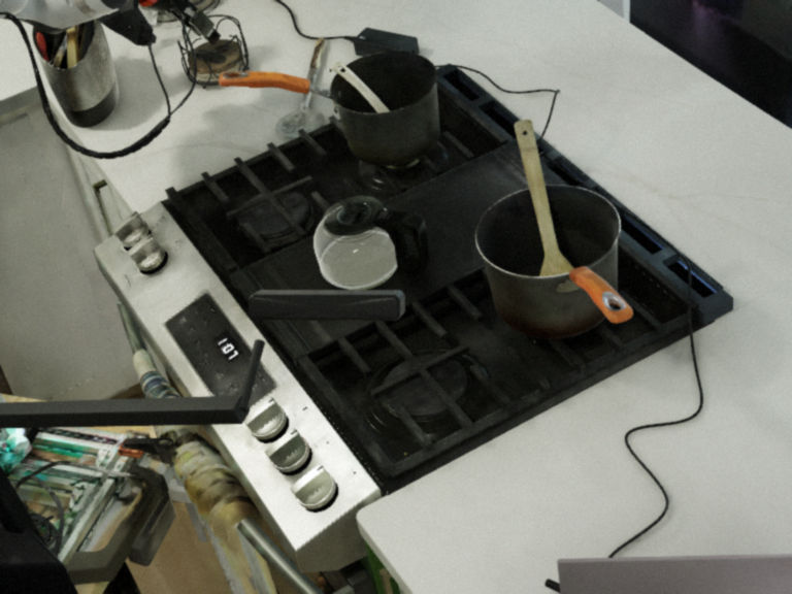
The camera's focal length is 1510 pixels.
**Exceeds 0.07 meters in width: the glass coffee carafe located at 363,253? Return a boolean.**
true

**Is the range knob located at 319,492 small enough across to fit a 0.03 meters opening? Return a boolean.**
false

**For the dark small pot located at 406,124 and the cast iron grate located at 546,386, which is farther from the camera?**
dark small pot

